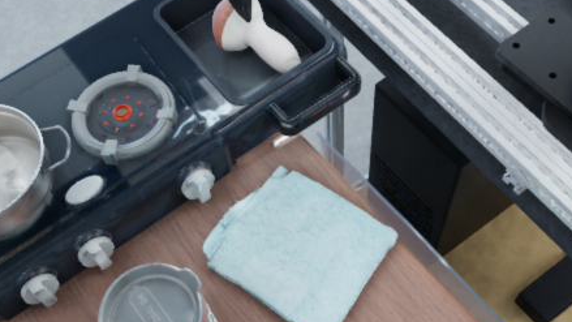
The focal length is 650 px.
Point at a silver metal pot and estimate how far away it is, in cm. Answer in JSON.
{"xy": [17, 168], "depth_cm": 47.7}
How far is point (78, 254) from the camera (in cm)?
47.4
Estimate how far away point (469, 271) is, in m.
1.029
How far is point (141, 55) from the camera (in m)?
0.528
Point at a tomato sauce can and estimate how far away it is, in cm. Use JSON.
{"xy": [150, 300], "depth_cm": 40.6}
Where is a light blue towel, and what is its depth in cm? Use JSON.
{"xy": [299, 252], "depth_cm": 48.7}
